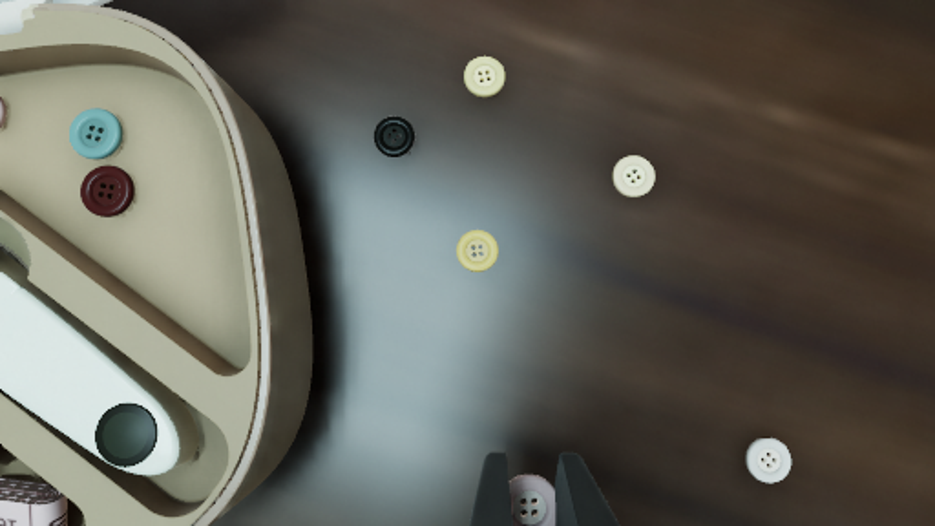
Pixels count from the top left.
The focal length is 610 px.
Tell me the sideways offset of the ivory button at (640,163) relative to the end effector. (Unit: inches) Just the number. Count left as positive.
-1.4
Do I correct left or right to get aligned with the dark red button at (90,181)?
left
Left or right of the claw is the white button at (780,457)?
right
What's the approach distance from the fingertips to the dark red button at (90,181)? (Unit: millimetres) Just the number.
51
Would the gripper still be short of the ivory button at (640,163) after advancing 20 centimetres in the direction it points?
no
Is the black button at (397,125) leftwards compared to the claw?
yes
